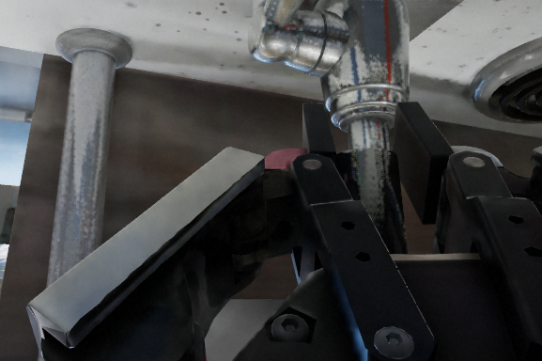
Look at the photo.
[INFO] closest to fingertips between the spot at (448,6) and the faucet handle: the faucet handle
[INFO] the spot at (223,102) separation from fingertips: 20.4 centimetres
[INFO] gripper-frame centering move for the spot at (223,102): 5.8 centimetres to the left, 7.4 centimetres down
